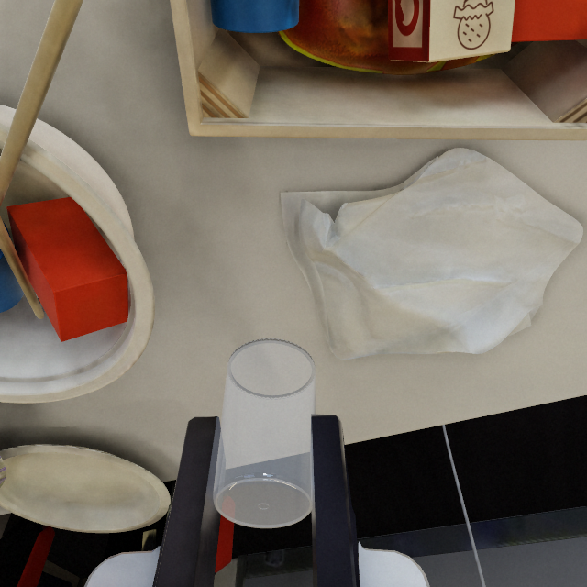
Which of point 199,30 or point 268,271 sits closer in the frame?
point 199,30

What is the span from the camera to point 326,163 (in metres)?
0.220

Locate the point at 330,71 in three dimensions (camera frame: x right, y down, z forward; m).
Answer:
(0.014, -0.085, 0.185)

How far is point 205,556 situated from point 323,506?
2.4cm

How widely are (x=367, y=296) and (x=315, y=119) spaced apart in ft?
0.417

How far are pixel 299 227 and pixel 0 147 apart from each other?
127 mm

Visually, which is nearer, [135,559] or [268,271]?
[135,559]

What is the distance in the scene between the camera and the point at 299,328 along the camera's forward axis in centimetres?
29.1

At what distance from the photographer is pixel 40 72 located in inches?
4.00

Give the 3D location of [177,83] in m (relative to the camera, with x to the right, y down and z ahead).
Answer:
(-0.047, -0.085, 0.198)

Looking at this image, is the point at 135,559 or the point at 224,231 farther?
the point at 224,231

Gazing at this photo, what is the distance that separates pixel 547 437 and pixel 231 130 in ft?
6.186

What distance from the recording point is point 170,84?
7.80 inches

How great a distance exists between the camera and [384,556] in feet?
0.276

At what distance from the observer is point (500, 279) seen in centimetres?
25.5

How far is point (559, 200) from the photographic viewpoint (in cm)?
23.1

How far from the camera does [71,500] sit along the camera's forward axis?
0.435m

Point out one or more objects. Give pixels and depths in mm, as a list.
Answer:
- white napkin (427, 279): 250 mm
- plate (71, 480): 411 mm
- red block (72, 289): 187 mm
- wooden chopstick (42, 59): 97 mm
